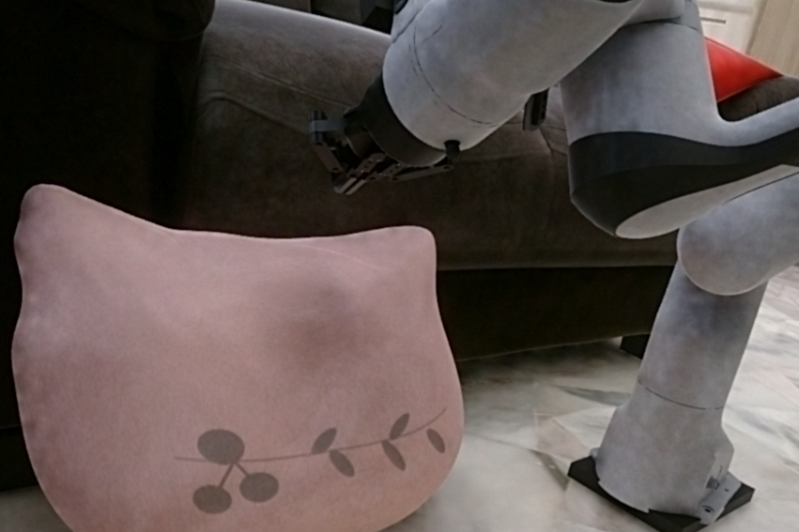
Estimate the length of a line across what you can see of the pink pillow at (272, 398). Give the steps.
True span ≈ 40.3 cm
Endpoints: (12, 368), (463, 420)
Span in pixels = √((463 − 12)² + (420 − 368)²) = 454 px
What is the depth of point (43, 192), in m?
0.620
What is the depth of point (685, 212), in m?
0.495
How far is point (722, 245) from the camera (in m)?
0.794
